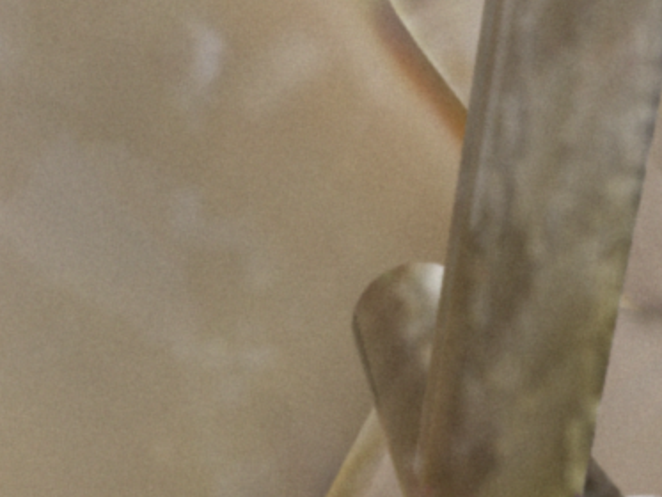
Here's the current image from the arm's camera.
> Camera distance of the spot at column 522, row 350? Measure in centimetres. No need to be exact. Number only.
22
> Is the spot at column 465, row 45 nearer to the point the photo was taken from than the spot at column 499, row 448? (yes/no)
No
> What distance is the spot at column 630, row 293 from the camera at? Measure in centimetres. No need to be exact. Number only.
49
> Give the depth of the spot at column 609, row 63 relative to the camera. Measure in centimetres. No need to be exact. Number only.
21
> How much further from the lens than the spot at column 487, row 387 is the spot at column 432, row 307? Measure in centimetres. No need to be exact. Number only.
5
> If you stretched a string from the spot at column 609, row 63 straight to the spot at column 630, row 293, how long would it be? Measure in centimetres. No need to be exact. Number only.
29
